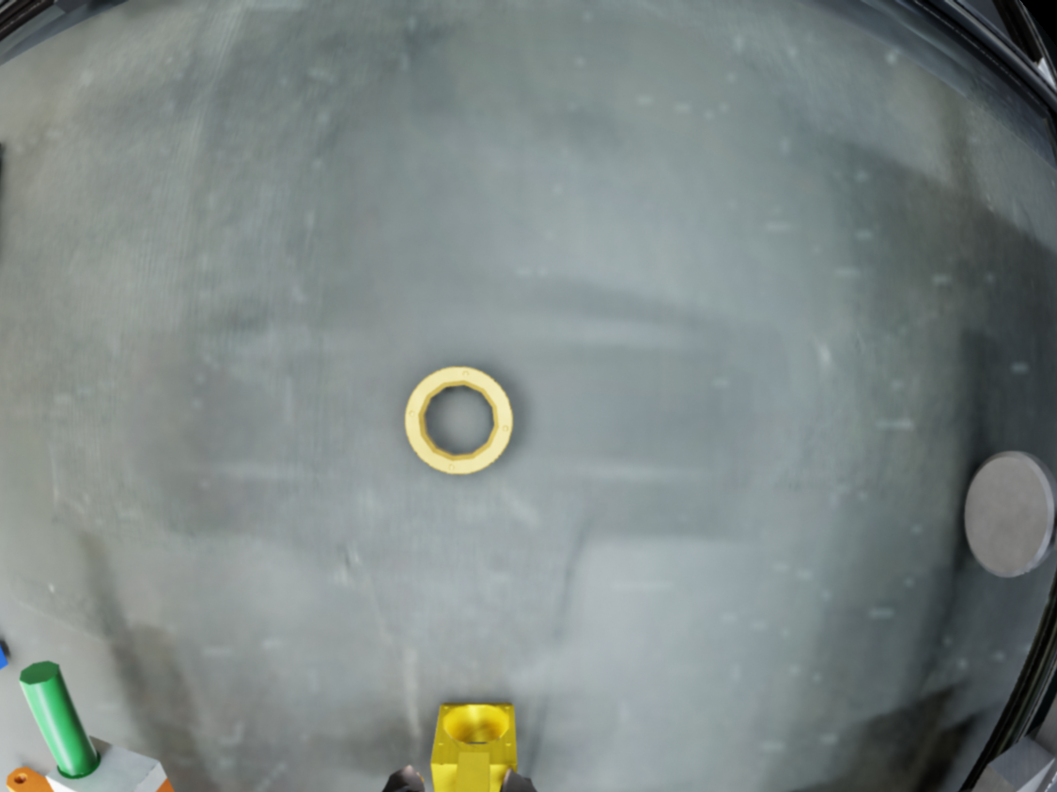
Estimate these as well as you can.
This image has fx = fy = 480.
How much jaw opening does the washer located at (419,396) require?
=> 2.5 centimeters.
